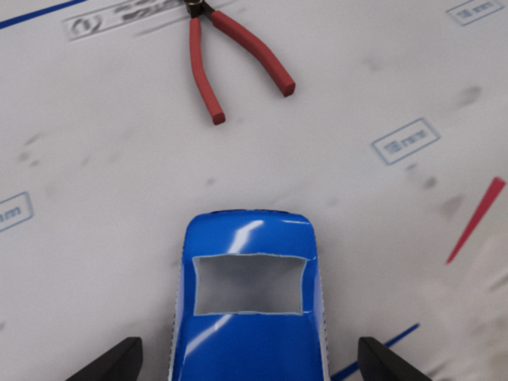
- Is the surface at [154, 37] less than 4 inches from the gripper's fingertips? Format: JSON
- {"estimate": false}
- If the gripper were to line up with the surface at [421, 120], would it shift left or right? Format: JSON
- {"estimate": "right"}
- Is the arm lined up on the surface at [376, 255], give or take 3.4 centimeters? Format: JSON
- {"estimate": false}
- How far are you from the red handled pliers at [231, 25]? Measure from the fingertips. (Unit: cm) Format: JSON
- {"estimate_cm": 16.0}
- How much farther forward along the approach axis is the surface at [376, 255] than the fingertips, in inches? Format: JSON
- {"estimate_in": 1.0}
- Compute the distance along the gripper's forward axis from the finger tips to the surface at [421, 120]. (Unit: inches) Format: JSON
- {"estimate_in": 2.0}
